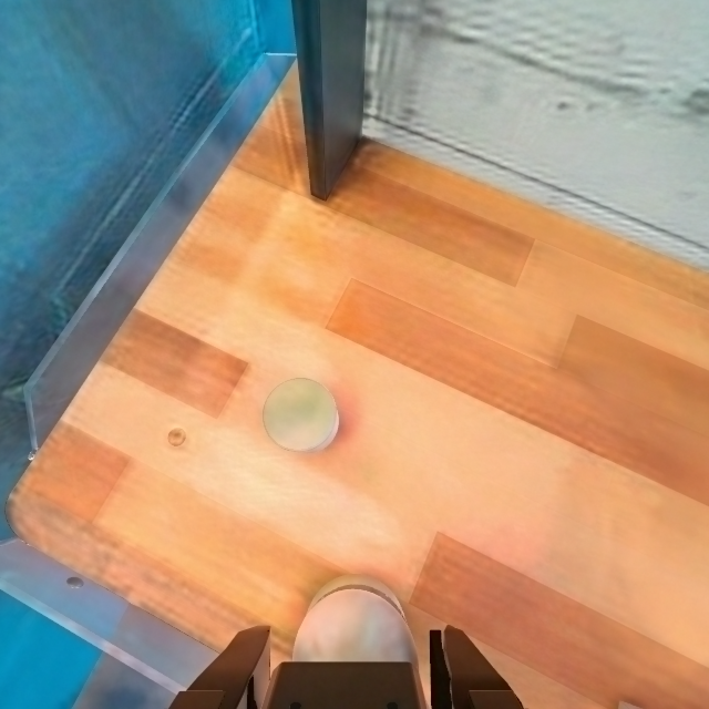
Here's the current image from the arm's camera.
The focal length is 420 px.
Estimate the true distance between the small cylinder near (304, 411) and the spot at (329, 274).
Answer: 7.8 cm
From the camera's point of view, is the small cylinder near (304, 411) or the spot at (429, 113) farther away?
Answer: The spot at (429, 113)
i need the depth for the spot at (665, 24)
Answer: 12.9 cm
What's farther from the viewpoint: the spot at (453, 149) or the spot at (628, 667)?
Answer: The spot at (453, 149)
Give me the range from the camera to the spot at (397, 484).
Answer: 18.1 cm
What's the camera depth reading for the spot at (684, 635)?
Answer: 16.7 cm
